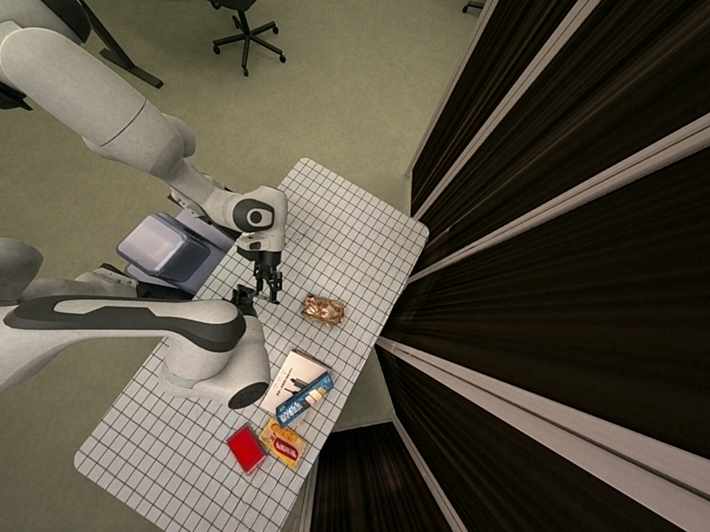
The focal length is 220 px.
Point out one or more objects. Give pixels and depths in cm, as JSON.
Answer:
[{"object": "gold foil snack bag", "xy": [335, 310], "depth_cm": 86.8}, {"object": "yellow snack box", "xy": [284, 439], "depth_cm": 76.7}, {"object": "blue long box", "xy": [325, 383], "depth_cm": 75.1}, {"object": "white cardboard box", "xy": [296, 362], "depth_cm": 80.2}]

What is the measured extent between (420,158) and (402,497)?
1857 millimetres

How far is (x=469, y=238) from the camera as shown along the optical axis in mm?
873

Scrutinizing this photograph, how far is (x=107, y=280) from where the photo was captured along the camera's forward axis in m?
0.787

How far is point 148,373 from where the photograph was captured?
2.612 ft

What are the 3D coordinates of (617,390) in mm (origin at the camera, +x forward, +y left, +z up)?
(219, -257, -123)

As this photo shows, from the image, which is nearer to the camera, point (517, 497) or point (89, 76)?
point (89, 76)

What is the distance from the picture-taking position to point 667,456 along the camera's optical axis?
165 mm

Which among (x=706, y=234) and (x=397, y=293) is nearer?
(x=706, y=234)

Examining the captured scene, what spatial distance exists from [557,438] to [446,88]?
151.9 centimetres

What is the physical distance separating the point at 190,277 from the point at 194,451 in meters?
0.669

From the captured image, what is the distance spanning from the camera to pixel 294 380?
0.788m

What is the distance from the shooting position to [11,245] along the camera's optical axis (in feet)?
1.660

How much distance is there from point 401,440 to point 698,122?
4.676ft

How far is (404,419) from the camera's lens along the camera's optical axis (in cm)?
114.9

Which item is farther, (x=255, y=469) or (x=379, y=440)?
(x=379, y=440)

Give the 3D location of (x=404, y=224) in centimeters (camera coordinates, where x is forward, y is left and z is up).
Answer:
(101.2, -22.2, 18.7)

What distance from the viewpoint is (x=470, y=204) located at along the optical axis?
2.969 ft
